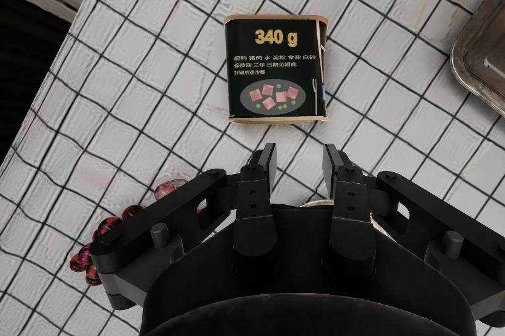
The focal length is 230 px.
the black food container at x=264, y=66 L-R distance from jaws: left: 3.0cm
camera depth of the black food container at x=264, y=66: 18.8cm
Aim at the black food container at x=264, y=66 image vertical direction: up
